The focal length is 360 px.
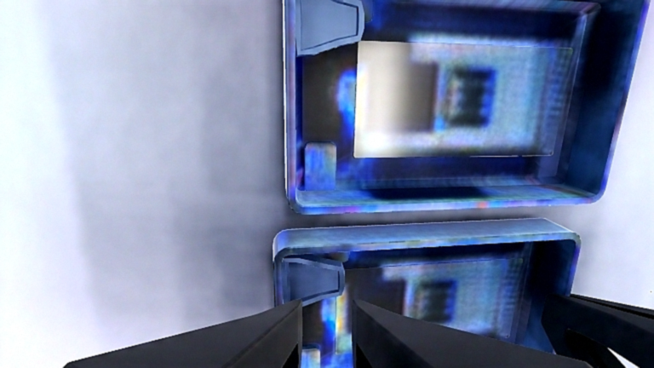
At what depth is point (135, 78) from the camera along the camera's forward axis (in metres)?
0.111

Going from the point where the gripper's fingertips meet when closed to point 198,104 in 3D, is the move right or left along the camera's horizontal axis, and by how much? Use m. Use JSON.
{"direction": "left", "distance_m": 0.042}

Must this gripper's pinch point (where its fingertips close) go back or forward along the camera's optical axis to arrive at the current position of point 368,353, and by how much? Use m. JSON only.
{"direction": "back", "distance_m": 0.035}

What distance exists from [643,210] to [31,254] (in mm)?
241

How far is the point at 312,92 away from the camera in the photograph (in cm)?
11.8

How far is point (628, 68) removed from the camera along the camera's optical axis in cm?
11.4

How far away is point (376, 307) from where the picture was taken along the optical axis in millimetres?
87

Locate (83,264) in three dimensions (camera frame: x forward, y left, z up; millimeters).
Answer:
(124, 85, -28)

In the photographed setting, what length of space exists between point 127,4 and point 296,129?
6.2 centimetres

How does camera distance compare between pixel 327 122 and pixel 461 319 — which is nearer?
pixel 327 122

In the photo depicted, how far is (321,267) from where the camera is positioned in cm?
11.8

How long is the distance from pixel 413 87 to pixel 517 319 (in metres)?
0.113

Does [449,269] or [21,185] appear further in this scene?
[449,269]

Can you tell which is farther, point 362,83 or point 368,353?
point 362,83

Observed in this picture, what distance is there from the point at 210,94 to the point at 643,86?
0.535 ft

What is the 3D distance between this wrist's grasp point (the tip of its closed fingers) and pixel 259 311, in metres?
0.040

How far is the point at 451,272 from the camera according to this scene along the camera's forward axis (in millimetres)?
144

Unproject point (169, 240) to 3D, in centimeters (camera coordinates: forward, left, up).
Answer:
(12.7, 5.6, -2.0)

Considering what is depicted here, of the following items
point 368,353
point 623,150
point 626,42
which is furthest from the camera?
point 623,150

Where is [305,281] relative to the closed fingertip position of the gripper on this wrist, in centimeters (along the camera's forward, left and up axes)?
(1.1, 0.7, 0.9)

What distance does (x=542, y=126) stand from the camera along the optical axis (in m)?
0.133

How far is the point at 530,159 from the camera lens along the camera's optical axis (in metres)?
0.137

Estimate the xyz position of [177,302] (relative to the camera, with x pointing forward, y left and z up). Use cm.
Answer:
(13.4, 5.6, -4.5)

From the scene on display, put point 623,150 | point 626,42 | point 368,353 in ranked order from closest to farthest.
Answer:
1. point 368,353
2. point 626,42
3. point 623,150

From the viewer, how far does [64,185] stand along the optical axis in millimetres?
116

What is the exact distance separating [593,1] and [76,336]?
218 millimetres

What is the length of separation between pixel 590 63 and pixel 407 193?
81 mm
